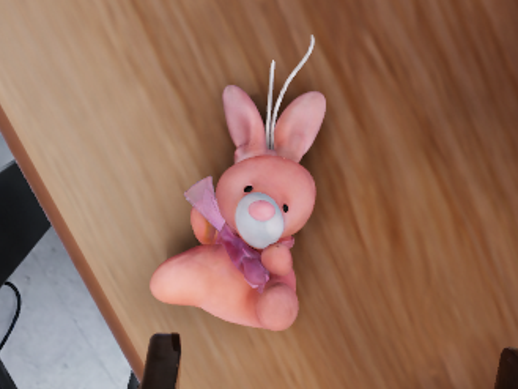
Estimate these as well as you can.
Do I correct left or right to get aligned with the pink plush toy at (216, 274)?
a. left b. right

a

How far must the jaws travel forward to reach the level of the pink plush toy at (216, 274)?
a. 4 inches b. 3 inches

b

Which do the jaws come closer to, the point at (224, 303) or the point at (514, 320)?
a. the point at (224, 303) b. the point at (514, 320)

a

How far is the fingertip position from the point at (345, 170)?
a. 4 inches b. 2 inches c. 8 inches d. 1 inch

a

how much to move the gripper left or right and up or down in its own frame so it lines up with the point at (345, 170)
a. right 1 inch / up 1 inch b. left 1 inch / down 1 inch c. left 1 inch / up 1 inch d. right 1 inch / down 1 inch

a

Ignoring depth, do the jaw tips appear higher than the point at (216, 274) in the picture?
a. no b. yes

a

